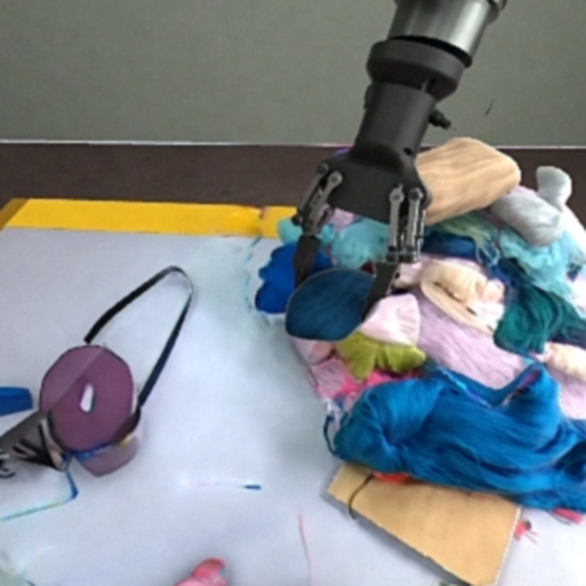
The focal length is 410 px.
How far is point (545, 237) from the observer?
1.716ft

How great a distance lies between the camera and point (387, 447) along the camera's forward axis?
466 mm

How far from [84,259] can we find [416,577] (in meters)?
0.845

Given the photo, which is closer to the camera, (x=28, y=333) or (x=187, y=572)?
(x=187, y=572)

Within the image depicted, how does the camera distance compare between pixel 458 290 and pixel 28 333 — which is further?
pixel 28 333

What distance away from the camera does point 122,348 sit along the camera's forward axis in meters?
0.685

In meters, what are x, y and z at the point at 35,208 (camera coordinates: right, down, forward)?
(-0.660, -0.196, 1.028)

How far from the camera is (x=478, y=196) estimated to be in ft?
1.765

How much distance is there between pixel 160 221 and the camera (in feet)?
3.221

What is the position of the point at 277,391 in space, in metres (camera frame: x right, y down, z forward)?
(-0.029, 0.164, 0.622)

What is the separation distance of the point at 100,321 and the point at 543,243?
26.88 inches

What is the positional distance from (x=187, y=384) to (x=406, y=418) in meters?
0.345

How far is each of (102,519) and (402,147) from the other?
530 millimetres

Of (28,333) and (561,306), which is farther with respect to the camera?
(28,333)

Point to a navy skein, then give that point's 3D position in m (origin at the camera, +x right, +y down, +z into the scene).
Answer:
(339, 313), at (0.036, 0.024, 0.351)

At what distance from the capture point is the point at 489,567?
42.6 cm

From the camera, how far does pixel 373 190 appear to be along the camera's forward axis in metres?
0.342

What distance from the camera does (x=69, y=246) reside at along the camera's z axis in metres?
0.911
